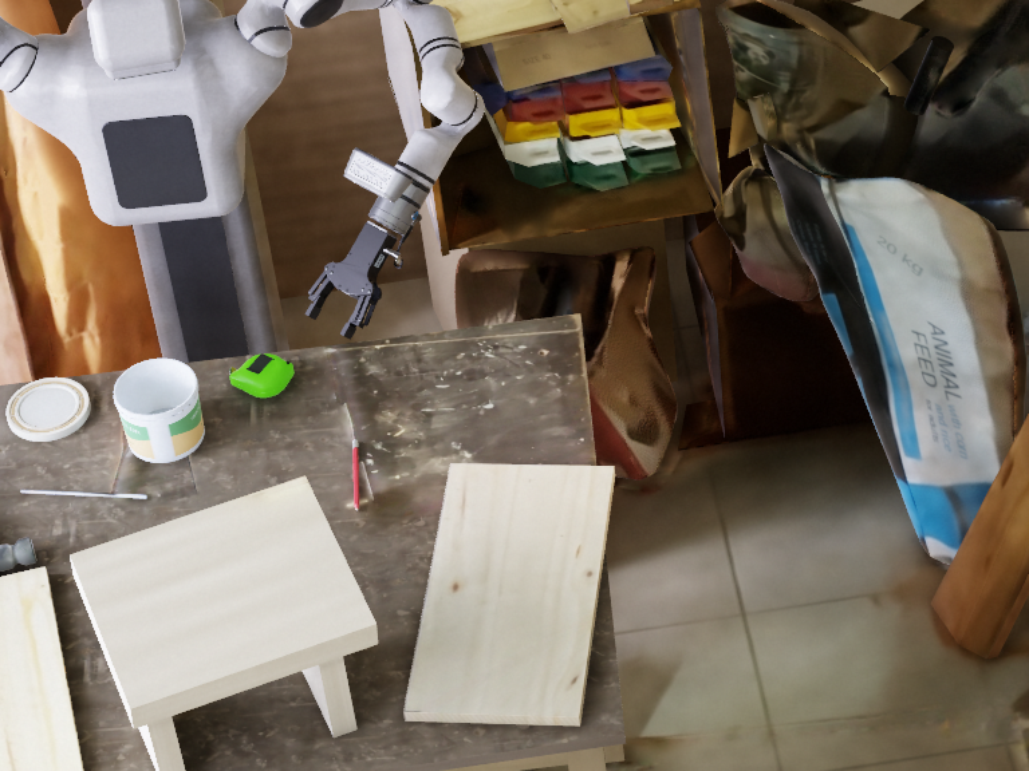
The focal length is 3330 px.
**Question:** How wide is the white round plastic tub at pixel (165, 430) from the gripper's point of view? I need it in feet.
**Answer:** About 0.3 feet.

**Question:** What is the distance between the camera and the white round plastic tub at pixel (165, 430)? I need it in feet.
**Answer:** About 14.1 feet.

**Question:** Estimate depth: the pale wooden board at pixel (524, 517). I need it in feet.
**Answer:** About 13.8 feet.

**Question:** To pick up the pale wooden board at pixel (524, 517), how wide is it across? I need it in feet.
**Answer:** About 0.7 feet.

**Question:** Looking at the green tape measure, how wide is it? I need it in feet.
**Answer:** About 0.2 feet.

